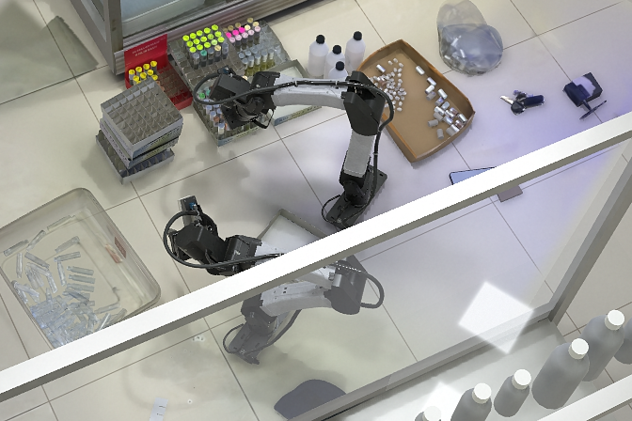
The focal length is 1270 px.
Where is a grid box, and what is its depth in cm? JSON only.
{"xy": [153, 113], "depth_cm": 306.6}
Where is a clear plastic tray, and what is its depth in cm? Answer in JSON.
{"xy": [96, 230], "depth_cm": 312.0}
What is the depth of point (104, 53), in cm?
329.3
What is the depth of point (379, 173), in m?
3.253
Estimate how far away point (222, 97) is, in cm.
294.4
